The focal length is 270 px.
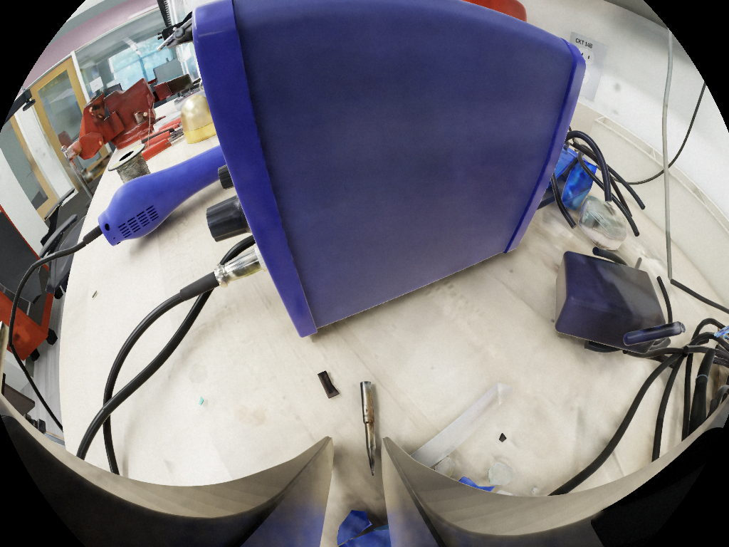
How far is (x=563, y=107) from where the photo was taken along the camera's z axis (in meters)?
0.082

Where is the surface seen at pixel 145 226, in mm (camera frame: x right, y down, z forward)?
(-190, -41, 177)

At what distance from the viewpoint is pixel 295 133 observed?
58 mm

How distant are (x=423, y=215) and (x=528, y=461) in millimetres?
125

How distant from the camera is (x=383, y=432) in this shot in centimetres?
10.6

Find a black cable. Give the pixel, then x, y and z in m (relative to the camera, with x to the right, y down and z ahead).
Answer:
(163,355), at (-0.109, 0.044, 0.113)

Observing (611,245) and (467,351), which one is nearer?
(467,351)

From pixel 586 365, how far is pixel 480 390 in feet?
0.247

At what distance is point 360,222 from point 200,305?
107 millimetres

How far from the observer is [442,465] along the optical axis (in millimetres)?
91

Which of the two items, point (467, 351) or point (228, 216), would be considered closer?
point (228, 216)

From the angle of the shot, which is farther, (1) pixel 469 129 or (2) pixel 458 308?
(2) pixel 458 308

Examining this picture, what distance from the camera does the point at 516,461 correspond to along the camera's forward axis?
91 millimetres

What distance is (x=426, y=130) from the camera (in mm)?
73

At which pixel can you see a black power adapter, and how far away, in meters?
(590, 306), 0.102 meters

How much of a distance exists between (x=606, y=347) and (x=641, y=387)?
0.153 feet

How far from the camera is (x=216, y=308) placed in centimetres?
14.7

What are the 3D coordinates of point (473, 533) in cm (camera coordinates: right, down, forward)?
(1.1, 2.7, 1.7)

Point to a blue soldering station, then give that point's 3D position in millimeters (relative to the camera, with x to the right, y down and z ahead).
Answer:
(372, 111), at (2, -43, 62)

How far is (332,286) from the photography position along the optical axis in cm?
10.9
